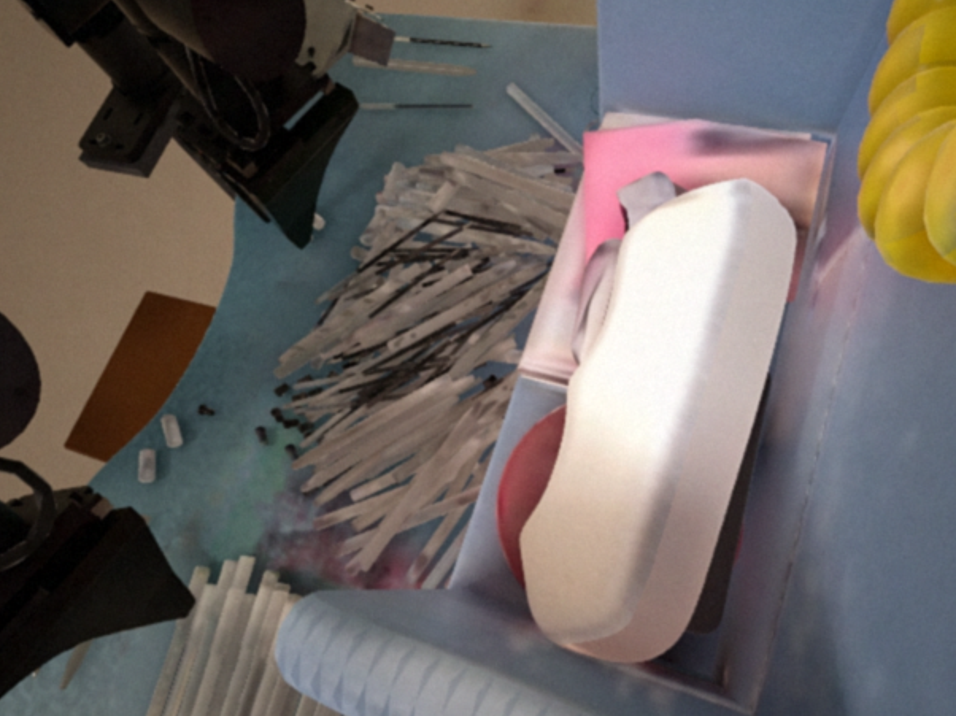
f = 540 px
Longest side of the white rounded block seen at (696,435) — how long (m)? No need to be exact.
0.13 m
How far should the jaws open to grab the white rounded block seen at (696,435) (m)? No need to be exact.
0.06 m
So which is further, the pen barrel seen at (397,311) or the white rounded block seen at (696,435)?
the pen barrel
